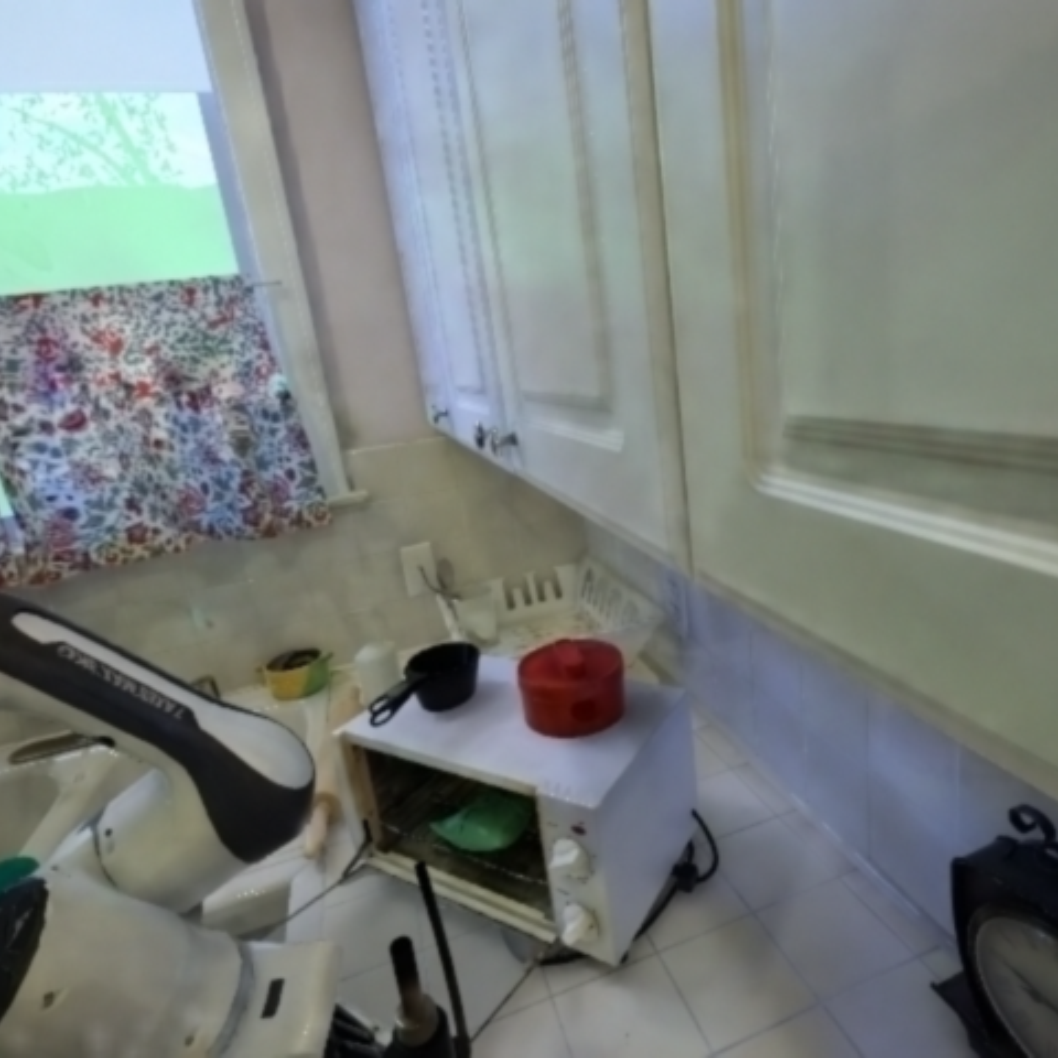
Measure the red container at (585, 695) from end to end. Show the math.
Physical span ~ 11.4 cm
Edge pixels: (520, 688), (625, 688)
Span in the image = 625 - 520 = 105 px
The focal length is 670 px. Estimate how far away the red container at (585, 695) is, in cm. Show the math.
Distance = focal length * physical span / span in the image = 670 * 11.4 / 105 = 72.7 cm
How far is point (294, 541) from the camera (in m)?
1.346
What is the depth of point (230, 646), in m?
1.349
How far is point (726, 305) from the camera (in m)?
0.244
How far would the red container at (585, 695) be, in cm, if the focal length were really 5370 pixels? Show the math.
Distance = focal length * physical span / span in the image = 5370 * 11.4 / 105 = 583.0 cm
